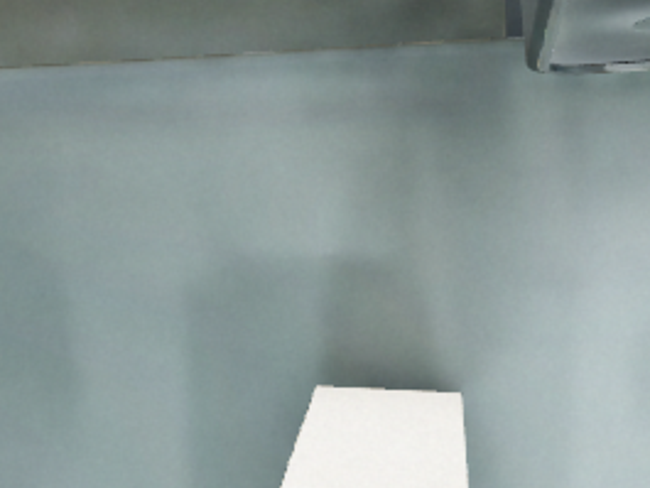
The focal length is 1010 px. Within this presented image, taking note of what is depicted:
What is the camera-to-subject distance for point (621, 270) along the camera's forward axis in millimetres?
146

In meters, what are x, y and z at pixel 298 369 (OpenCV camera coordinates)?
(-0.004, 0.018, 0.154)

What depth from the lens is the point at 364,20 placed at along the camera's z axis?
0.472 feet

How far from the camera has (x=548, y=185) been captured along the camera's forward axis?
5.70 inches

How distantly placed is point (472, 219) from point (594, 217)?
1.7cm

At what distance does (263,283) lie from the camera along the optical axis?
15.2 cm

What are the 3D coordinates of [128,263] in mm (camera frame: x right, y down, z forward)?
(-29, 3, 154)

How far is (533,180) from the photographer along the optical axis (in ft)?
0.475

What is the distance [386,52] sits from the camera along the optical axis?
0.142 metres

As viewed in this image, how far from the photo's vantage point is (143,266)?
0.154 m

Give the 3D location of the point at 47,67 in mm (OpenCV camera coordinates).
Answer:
(-41, -26, 149)

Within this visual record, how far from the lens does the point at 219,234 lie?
0.497 feet

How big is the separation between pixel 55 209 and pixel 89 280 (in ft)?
0.039

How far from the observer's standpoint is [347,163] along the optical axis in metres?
0.147
